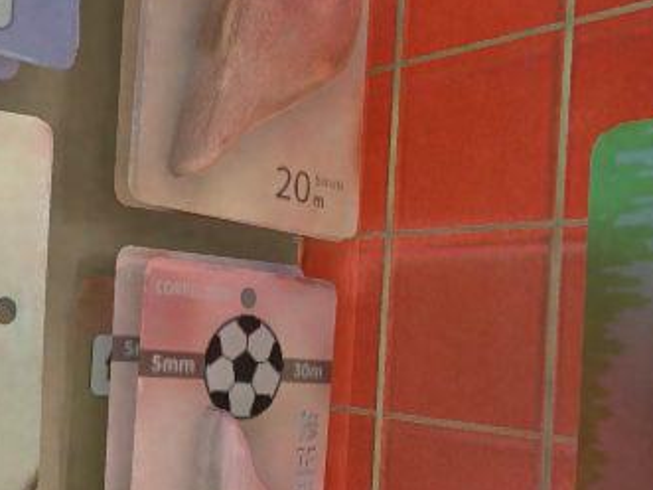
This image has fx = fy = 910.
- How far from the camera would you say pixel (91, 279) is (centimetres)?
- About 27.8 cm from the camera.
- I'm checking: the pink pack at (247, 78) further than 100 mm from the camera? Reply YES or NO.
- YES.
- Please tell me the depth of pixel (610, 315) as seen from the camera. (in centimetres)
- I'd estimate 14.8 cm.
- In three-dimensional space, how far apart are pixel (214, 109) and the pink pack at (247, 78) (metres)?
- They're about 0.016 m apart.
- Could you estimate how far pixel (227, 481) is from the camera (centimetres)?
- Maybe 26.2 cm.
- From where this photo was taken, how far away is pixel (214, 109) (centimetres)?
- 26.1 cm, roughly.
